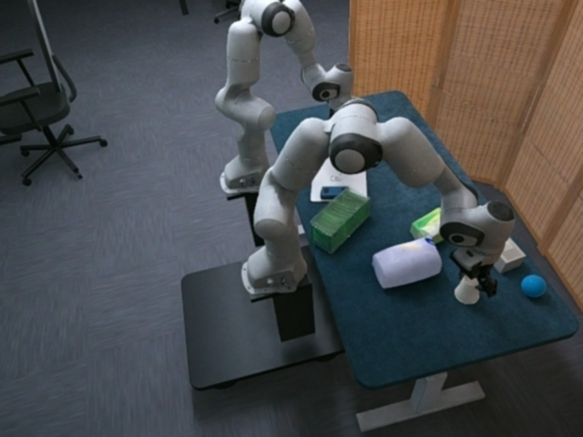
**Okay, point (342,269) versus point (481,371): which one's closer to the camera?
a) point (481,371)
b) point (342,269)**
b

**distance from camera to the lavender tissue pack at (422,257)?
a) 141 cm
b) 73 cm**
a

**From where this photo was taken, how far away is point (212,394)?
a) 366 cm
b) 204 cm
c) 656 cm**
b

